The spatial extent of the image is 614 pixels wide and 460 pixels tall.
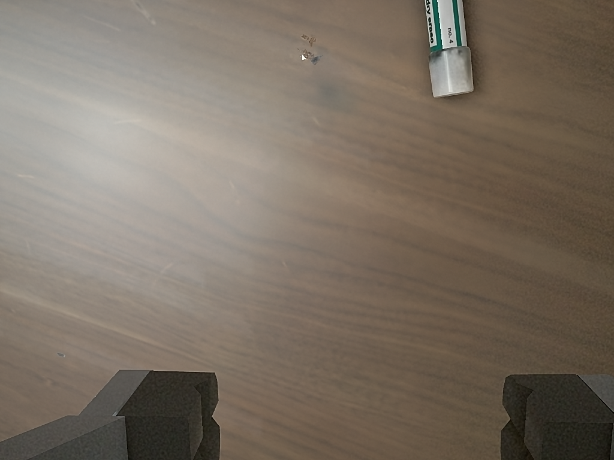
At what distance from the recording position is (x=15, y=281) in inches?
12.00

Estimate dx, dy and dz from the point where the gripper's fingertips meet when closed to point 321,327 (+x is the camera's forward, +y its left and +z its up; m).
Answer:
(0.208, 0.001, -0.021)

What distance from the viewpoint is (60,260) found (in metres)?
0.302

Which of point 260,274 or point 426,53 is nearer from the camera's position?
point 426,53

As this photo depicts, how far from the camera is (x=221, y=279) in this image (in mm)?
299

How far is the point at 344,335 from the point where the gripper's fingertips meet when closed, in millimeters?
210

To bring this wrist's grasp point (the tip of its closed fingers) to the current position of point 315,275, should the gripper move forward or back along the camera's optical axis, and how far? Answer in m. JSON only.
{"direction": "forward", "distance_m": 0.203}

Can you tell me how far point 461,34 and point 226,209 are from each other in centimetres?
13.8

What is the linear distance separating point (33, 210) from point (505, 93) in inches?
9.47

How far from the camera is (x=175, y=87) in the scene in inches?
11.16

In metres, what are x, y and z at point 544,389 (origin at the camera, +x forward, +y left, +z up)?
(0.081, -0.033, -0.022)

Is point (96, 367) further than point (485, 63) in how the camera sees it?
Yes

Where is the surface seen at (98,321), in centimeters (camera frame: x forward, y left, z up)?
(30.7, 10.9, -4.8)

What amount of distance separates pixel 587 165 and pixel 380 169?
9.9 cm

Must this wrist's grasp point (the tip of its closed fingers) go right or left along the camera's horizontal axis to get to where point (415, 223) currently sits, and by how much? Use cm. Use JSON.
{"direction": "right", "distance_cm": 4.6}

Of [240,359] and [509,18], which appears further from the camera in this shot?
[240,359]

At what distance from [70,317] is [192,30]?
0.160 metres

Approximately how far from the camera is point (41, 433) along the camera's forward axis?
0.069 m

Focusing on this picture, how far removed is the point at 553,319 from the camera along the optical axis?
0.967 feet

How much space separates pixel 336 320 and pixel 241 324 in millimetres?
49

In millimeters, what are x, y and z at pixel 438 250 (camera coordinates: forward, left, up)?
(291, -66, -10)

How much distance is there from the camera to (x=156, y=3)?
0.277 m

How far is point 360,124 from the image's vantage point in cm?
28.2

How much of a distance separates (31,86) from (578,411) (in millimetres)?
288

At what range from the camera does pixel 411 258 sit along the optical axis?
29.3cm
